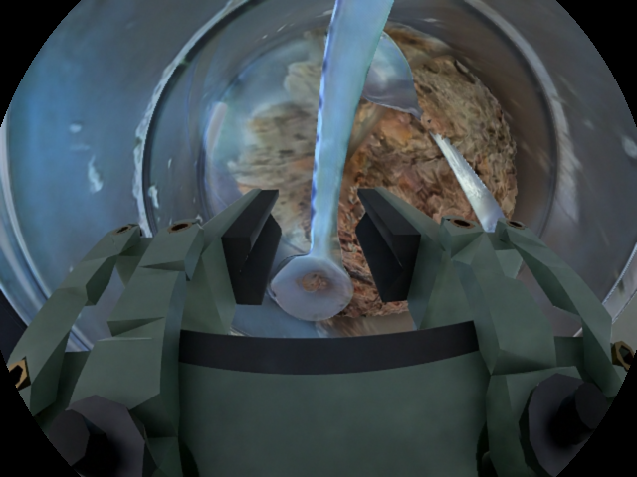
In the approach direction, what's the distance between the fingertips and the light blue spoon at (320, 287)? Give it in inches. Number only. 2.4
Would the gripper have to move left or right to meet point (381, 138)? right
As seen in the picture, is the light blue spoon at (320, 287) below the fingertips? Yes
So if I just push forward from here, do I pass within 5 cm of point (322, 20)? No
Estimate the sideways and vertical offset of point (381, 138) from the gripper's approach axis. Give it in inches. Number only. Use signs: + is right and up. 1.5, 1.3
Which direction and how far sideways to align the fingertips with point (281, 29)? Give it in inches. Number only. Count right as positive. -0.7
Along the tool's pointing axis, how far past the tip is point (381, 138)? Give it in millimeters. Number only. 38
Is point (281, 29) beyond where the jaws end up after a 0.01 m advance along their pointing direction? Yes
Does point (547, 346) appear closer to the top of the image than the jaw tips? No
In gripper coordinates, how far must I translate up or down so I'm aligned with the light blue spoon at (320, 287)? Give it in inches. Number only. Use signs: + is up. -3.5
